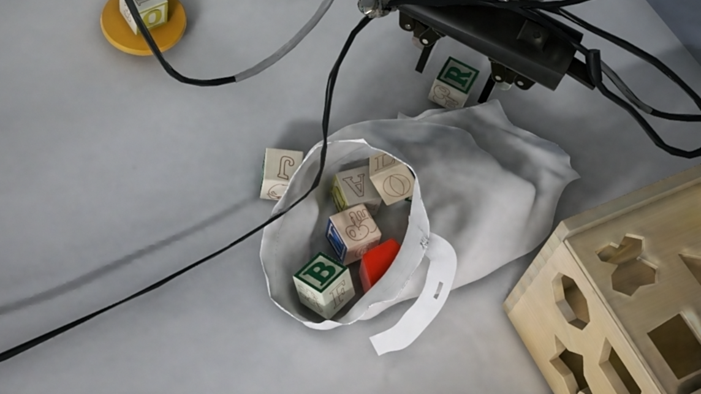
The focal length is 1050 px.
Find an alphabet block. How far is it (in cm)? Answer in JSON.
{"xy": [458, 84], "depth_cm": 88.7}
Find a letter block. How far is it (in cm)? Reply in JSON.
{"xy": [325, 273], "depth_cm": 76.6}
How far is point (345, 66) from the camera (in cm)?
92.0
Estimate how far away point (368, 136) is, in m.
0.718
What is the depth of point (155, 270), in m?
0.789
